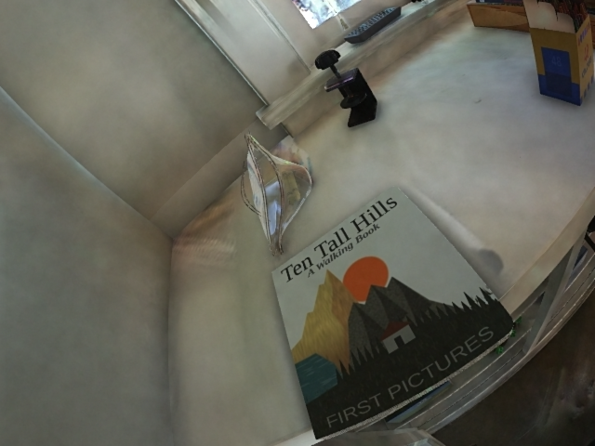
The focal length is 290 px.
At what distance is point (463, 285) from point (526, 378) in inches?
43.76

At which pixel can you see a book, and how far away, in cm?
(360, 360), 19.2 cm

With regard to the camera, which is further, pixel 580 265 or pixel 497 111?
pixel 580 265

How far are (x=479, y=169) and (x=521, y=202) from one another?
0.059m

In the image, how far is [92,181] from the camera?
444 millimetres

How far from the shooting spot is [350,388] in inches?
7.15

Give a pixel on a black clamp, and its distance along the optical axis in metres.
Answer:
[363, 105], 0.433 metres

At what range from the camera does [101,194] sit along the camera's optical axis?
450mm

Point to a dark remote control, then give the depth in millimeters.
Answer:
(382,20), 417 millimeters

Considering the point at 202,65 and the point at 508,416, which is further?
the point at 508,416

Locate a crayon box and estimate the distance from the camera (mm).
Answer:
(566, 68), 173 mm

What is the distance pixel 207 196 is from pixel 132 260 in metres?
0.202

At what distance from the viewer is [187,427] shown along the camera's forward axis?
254 mm

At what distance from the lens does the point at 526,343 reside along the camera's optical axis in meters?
0.685

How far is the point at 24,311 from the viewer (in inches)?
7.77

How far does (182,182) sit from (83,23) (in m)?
0.366

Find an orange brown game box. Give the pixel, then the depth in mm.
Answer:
(522,23), 294 mm

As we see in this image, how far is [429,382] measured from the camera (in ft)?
0.501

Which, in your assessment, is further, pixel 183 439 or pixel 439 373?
pixel 183 439

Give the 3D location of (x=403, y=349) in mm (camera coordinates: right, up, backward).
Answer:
(74, -88, -178)

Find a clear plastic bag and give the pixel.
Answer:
(277,185)

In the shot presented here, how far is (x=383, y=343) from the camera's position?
0.190m

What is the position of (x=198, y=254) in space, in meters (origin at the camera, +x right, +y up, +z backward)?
(-0.169, -0.053, -0.471)
